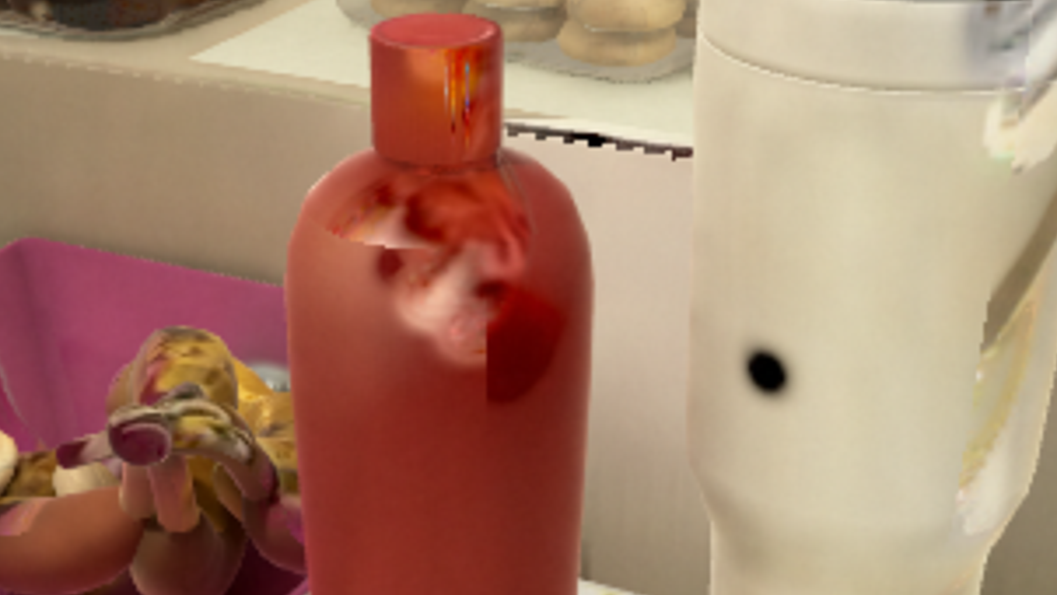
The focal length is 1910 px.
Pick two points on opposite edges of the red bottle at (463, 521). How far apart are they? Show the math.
Physical size ≈ 7.3 cm
Endpoints: (301, 521), (581, 521)
Size in pixels = 581 - 301 = 280 px
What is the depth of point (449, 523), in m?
0.48
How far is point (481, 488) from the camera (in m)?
0.47
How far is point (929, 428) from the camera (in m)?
0.49
